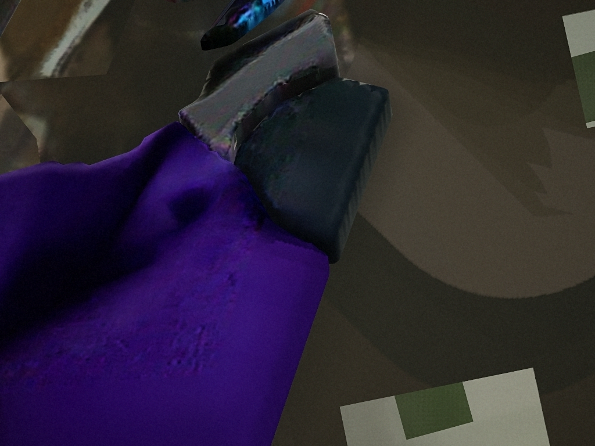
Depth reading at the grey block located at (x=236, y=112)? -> 573 mm.
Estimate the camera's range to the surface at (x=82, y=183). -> Around 582 mm.
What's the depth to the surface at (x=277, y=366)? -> I'd estimate 566 mm.
